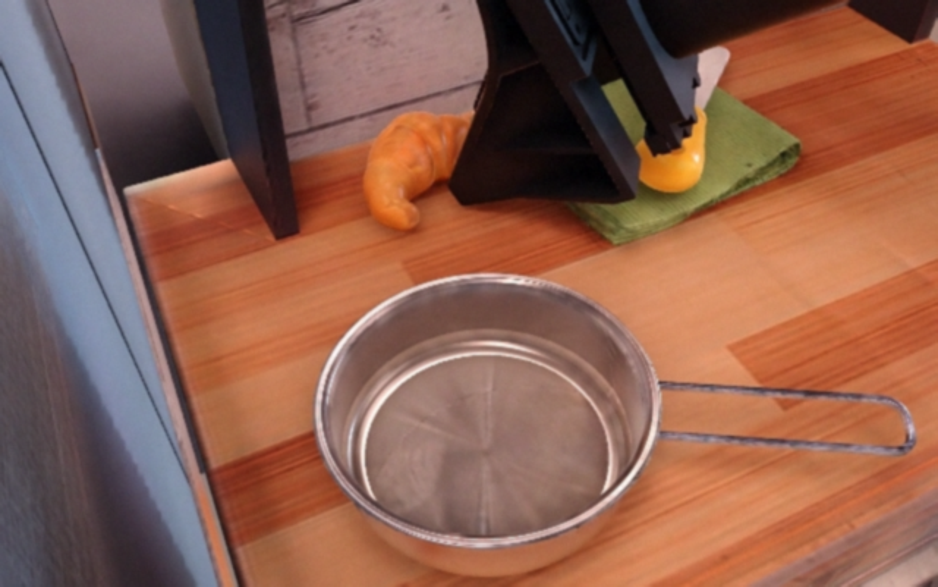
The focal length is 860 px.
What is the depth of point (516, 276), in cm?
27.9
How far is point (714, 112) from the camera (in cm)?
38.1
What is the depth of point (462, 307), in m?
0.285
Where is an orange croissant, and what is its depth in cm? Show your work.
Position in the image: (424, 138)
Opposite edges: (370, 150), (444, 180)
Size in pixels = sqrt((444 - 370)^2 + (180 - 150)^2) = 80 px
Actual size ≈ 3.3 cm
Distance = focal length * actual size / size in pixels = 860 * 3.3 / 80 = 35.5 cm
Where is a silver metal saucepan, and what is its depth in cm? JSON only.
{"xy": [512, 471], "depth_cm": 26.2}
